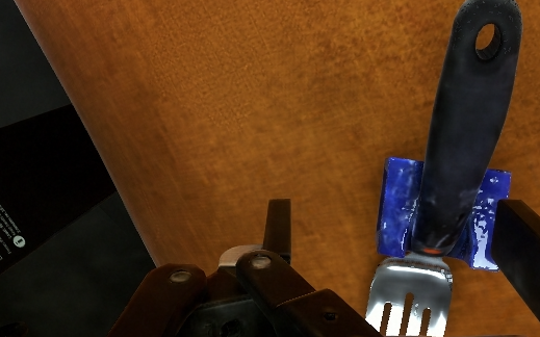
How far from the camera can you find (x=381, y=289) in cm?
26.1

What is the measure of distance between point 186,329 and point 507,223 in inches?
3.98

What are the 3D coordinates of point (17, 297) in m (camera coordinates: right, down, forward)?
(-0.497, 0.255, 0.983)

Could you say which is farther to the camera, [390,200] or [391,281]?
[391,281]

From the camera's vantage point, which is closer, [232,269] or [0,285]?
[232,269]

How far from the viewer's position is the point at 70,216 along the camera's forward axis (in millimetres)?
346

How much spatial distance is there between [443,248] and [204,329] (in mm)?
133

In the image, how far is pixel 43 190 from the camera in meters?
0.338

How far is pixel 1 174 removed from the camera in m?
0.317

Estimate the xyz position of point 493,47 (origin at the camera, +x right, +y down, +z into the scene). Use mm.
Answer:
(78, -42, 168)

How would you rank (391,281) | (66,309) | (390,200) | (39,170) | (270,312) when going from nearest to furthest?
1. (270,312)
2. (390,200)
3. (391,281)
4. (39,170)
5. (66,309)

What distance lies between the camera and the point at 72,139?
0.383 meters

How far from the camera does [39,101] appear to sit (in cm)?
81.2

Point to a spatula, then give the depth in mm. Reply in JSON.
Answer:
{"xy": [434, 206], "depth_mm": 195}

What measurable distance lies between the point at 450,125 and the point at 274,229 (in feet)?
0.264

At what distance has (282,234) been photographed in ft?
0.444

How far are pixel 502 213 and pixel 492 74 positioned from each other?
0.048 m

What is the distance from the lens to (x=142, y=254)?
868 millimetres
